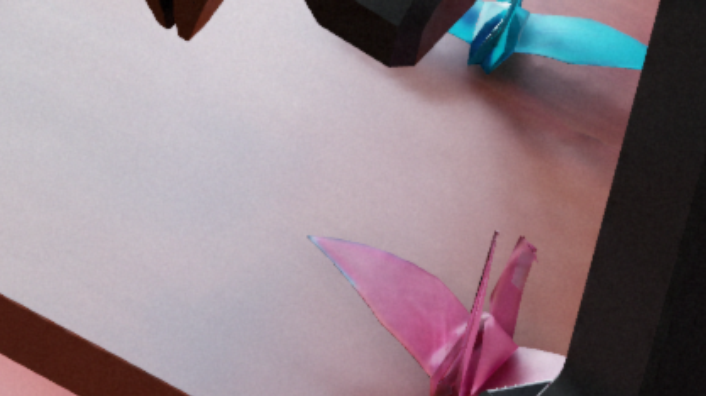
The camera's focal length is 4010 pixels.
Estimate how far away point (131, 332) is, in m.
1.264
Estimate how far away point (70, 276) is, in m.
1.281
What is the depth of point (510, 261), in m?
1.257
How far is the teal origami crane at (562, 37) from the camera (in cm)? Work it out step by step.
Physical span ~ 6.3 cm
Opposite edges: (459, 37), (632, 37)
Span in the image = 632 - 459 = 173 px
Distance = focal length * physical span / span in the image = 4010 * 6.3 / 173 = 146.0 cm
